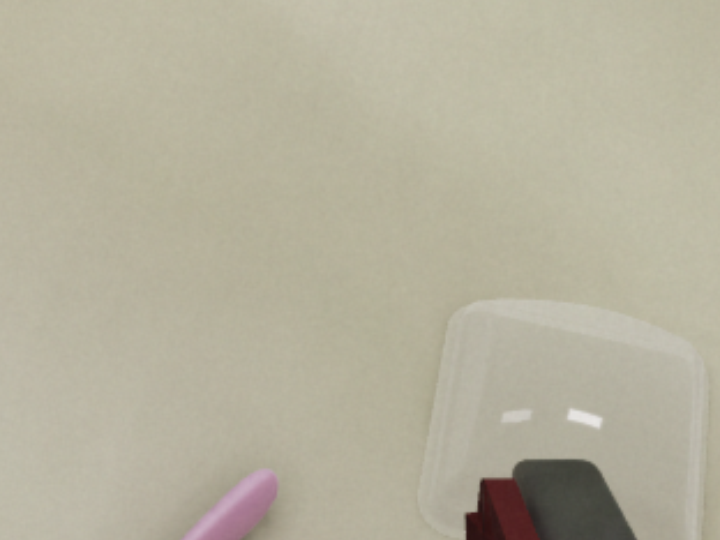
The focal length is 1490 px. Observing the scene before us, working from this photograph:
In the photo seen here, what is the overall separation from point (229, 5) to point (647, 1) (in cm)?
13.9

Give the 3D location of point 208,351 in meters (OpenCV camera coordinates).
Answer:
(-0.042, 0.023, 0.418)

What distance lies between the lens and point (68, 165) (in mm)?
447

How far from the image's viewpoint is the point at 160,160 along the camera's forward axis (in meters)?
0.452

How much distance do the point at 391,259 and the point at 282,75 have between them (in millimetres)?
76

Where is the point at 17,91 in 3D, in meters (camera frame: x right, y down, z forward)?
(-0.108, -0.056, 0.461)

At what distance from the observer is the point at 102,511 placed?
0.388 meters

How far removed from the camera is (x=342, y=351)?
1.388 feet

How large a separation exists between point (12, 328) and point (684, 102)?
0.733 ft

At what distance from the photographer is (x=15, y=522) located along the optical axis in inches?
15.07

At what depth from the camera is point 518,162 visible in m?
0.468

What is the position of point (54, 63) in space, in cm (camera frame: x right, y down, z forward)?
(-9.7, -6.6, 46.9)

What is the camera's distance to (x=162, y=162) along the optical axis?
1.483ft

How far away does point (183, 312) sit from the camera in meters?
0.424

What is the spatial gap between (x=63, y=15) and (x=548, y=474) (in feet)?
1.347

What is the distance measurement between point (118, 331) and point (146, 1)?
128 mm

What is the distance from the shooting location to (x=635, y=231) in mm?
458
